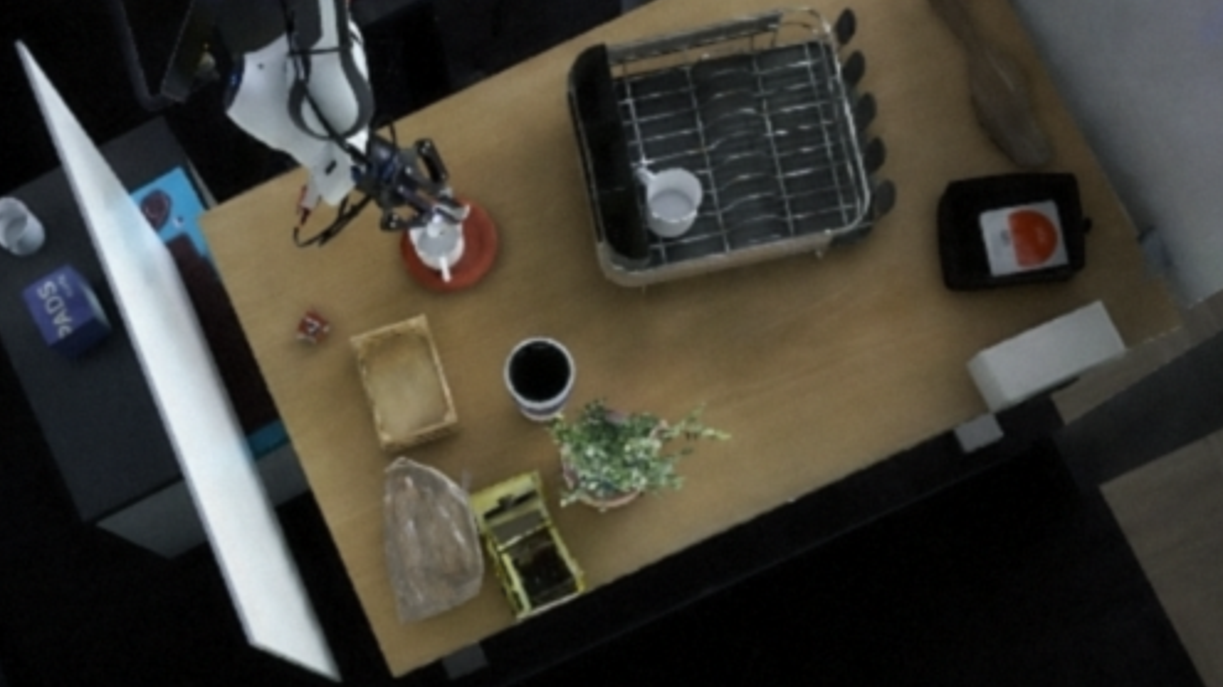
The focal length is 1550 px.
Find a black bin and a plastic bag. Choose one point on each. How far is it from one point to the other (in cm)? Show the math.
Black bin: pixel (972, 198), depth ≈ 213.2 cm
Plastic bag: pixel (445, 567), depth ≈ 207.6 cm
Gap in the image plane ≈ 88.2 cm
Depth gap = 213.2 - 207.6 = 5.6 cm
Distance = √(gap in the image plane² + depth gap²) = √(88.2² + 5.6²) = 88.4 cm
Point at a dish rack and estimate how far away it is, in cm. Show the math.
Location: (653, 275)
Edges: (705, 25), (755, 261)
Span in pixels = √((755 - 705)² + (261 - 25)²) = 241 px
Physical span ≈ 34.3 cm
Depth = focal length · physical span / span in pixels = 1550 · 34.3 / 241 = 220.6 cm
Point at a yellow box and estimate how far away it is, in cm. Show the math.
Location: (522, 507)
Edges: (502, 482), (551, 604)
Span in pixels = √((551 - 502)² + (604 - 482)²) = 131 px
Physical span ≈ 18.1 cm
Depth = focal length · physical span / span in pixels = 1550 · 18.1 / 131 = 214.2 cm
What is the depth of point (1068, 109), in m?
2.18
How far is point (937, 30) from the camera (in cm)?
217.9
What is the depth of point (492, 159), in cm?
223.3
